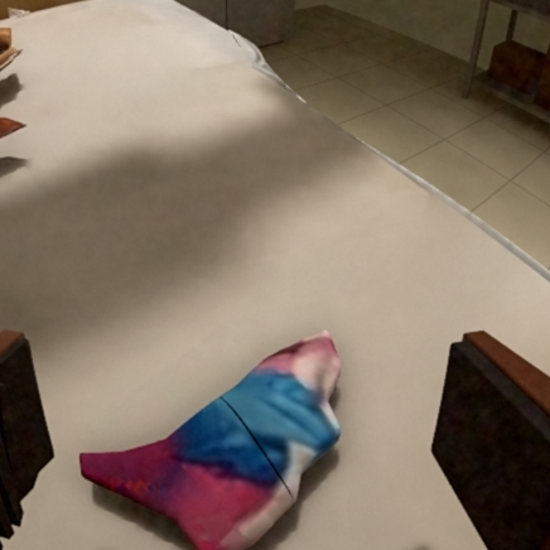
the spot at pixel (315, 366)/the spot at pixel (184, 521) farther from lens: spot at pixel (315, 366)
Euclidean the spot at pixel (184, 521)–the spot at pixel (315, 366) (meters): 0.06
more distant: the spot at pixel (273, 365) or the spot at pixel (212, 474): spot at pixel (273, 365)
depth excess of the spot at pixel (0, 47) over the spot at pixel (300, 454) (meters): 0.18
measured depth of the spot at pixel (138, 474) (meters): 0.11
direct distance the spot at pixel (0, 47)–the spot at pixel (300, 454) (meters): 0.38
